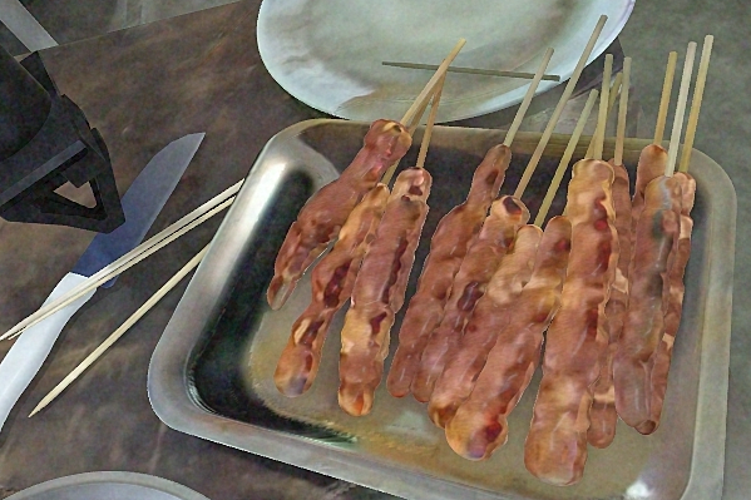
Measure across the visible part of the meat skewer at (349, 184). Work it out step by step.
Actual span ~ 19.7 cm
Edge pixels: (269, 285), (466, 40)
Span in the image = sqrt((466 - 269)**2 + (285 - 40)**2) = 314 px
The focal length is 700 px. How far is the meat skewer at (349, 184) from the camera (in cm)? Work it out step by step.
Depth = focal length * actual span / span in the image = 700 * 19.7 / 314 = 43.9 cm
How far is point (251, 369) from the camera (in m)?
0.421
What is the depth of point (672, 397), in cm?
33.9
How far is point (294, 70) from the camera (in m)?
0.553
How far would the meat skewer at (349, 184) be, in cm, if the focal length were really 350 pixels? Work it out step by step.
Depth = focal length * actual span / span in the image = 350 * 19.7 / 314 = 22.0 cm
